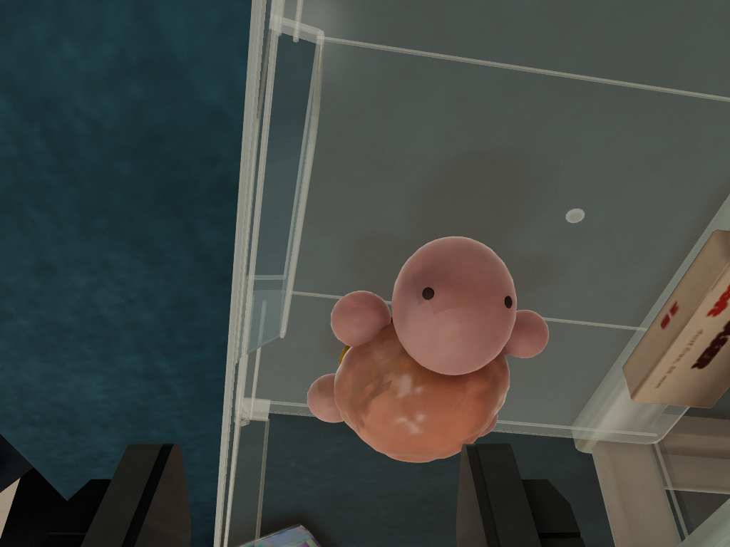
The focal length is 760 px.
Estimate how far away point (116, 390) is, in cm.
24.8
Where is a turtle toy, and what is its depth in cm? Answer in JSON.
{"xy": [385, 383], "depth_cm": 19.3}
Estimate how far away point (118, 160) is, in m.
0.180
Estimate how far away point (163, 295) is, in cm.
21.5
